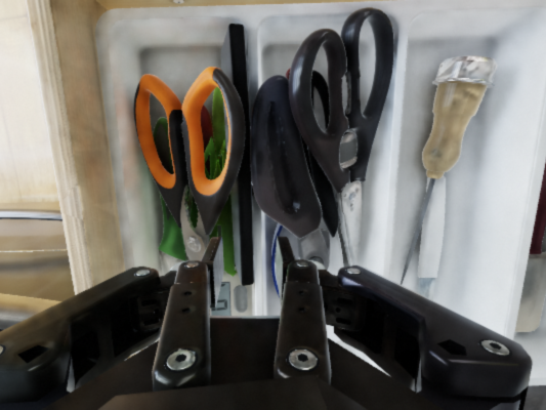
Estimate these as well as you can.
- Given the white handled paring knife at (435, 204) and the spot at (93, 374), return the one farther from the camera.
- the white handled paring knife at (435, 204)
- Compare the ice pick at (455, 110) with the spot at (402, 195): which one is closer to the camera?
- the ice pick at (455, 110)
- The black handled scissors at (348, 198) — depth? Spell it out.
- twenty-two centimetres
